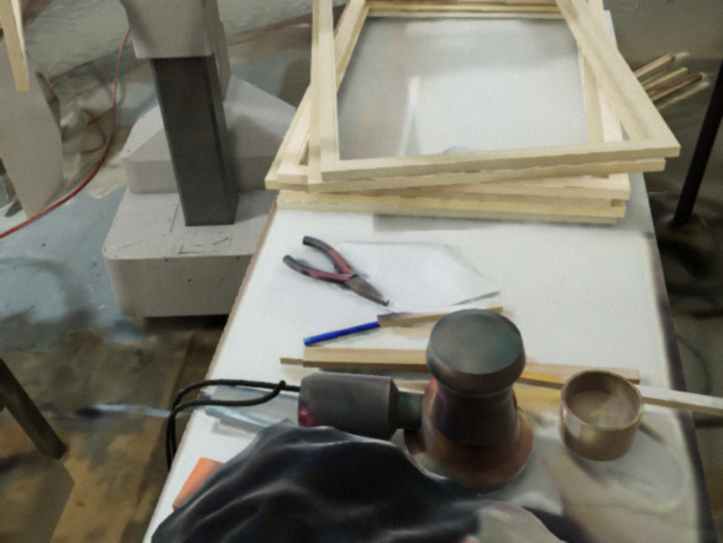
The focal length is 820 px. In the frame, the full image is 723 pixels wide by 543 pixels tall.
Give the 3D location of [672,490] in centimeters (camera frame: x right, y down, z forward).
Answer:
(26.6, 18.7, 70.3)

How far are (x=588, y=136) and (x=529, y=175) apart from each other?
0.151 m

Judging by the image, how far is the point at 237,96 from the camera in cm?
211.5

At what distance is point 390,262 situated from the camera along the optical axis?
948mm

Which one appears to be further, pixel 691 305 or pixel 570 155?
pixel 691 305

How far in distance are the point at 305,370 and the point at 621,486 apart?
31.9 centimetres

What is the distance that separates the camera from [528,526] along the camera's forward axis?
0.548 m

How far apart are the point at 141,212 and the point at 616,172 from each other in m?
1.428

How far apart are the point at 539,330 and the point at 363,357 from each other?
0.191 m

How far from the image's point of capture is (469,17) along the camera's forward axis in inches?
57.51

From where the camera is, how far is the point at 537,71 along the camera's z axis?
129.8cm

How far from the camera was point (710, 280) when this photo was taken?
2.152 metres

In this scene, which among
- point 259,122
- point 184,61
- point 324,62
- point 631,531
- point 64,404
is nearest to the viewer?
point 631,531

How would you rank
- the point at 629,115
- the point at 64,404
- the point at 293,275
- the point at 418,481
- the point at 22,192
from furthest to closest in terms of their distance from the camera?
1. the point at 22,192
2. the point at 64,404
3. the point at 629,115
4. the point at 293,275
5. the point at 418,481

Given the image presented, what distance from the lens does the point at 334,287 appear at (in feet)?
3.016

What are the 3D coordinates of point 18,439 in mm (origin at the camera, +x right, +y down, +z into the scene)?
(-779, 381, 1864)

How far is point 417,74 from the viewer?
4.292 feet

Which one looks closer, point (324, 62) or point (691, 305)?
point (324, 62)

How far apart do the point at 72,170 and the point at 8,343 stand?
2.781 feet

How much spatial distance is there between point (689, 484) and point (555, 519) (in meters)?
0.124

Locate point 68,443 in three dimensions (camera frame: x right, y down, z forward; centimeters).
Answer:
(-66.0, 38.7, 184.9)

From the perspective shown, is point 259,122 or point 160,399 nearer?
point 160,399

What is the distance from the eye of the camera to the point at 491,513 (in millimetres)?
545
